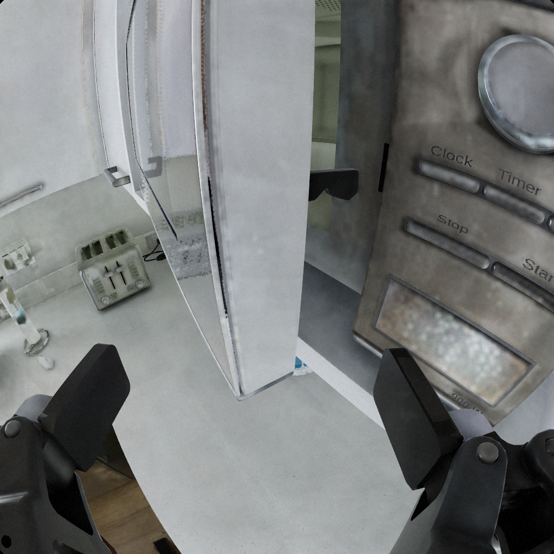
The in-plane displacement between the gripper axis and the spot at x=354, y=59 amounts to 4.5 centimetres right and 11.7 centimetres up.
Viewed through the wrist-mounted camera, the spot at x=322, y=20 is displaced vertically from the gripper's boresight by 30.5 centimetres up.
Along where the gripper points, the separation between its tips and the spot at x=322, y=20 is 29.6 centimetres.
